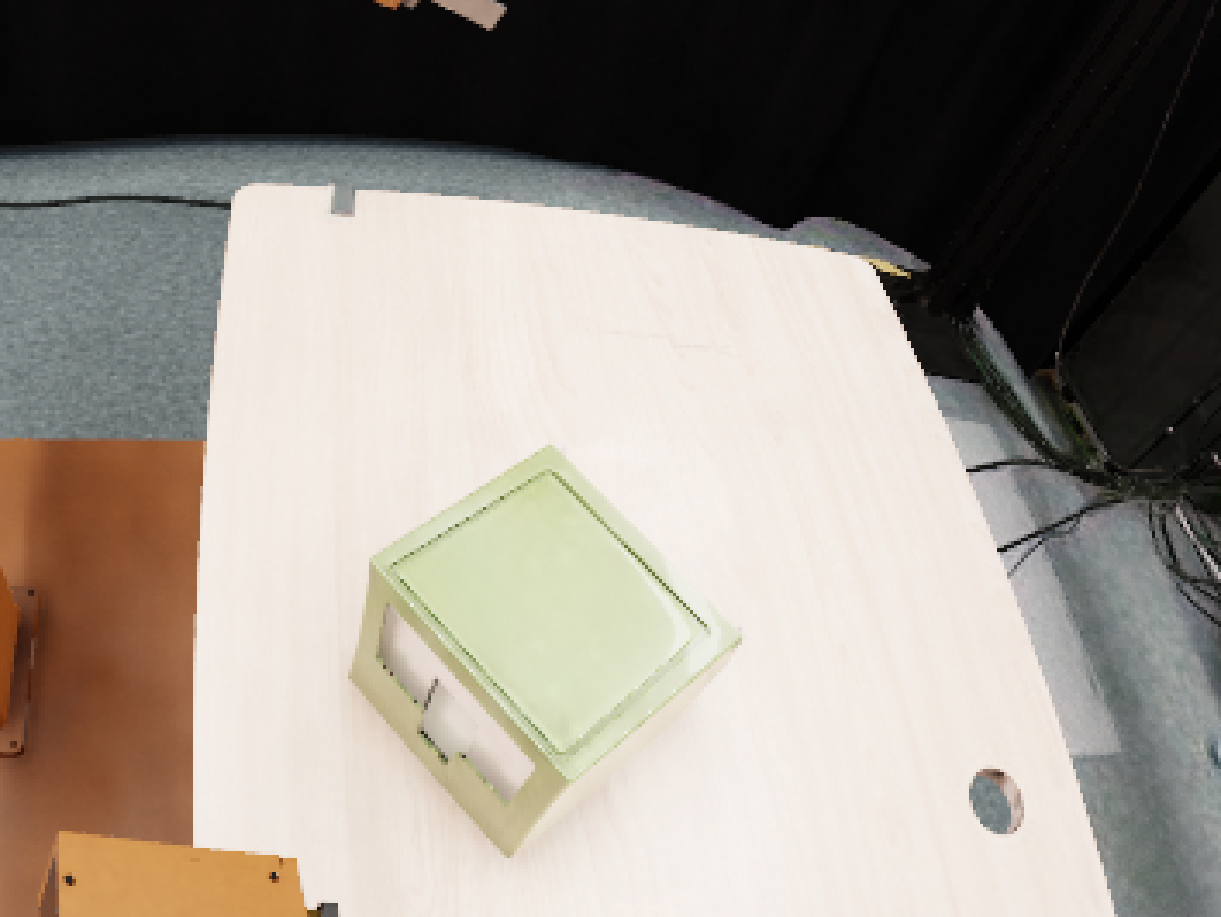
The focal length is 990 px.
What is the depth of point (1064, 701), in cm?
151.7
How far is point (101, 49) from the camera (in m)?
1.44
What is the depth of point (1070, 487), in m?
1.81
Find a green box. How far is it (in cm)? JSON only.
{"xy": [563, 622], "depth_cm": 45.8}
